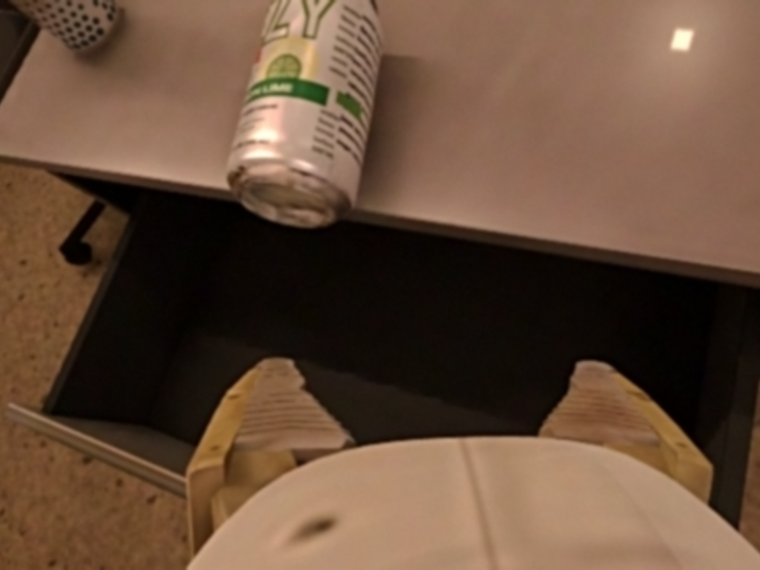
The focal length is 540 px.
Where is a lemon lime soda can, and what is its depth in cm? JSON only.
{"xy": [303, 67], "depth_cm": 25.3}
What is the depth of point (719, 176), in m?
0.238
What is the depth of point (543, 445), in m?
0.078
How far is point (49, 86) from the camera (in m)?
0.415
